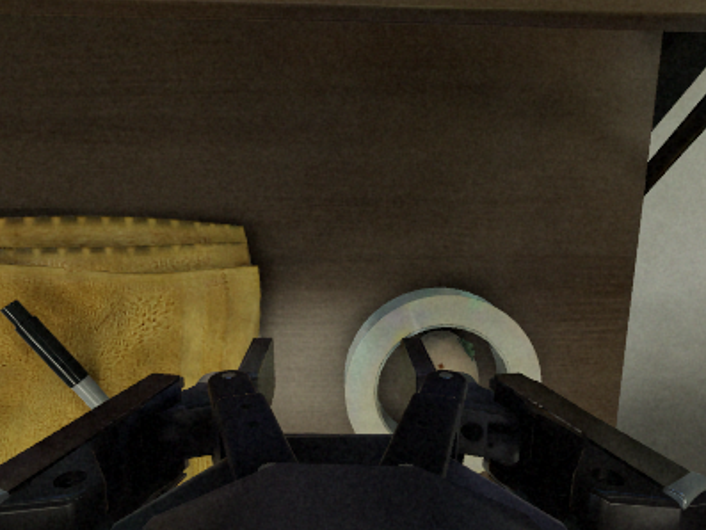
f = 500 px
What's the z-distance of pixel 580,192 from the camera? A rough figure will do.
About 12in.
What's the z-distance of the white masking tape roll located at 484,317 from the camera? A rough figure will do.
About 11in.
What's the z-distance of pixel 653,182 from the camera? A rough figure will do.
About 12in.
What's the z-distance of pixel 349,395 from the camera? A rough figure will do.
About 11in.
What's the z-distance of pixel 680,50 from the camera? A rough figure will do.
About 11in.
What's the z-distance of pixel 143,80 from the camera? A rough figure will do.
About 11in.
